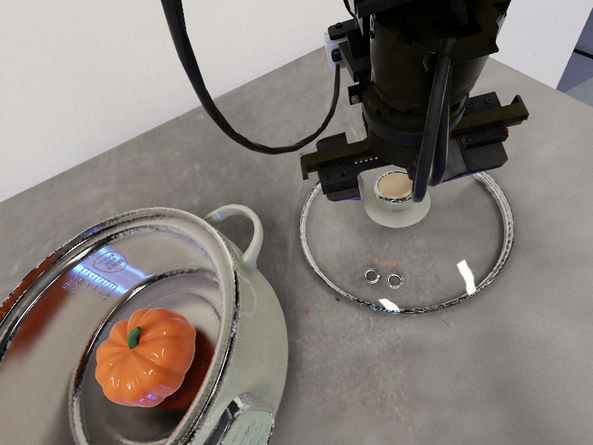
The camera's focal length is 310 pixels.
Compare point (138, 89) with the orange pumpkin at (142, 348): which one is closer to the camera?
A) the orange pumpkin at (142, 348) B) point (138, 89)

A

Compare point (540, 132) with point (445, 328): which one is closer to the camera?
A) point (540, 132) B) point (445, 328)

B

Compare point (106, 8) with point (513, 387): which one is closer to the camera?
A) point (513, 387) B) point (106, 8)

A

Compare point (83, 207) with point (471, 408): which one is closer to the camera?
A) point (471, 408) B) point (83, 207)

A

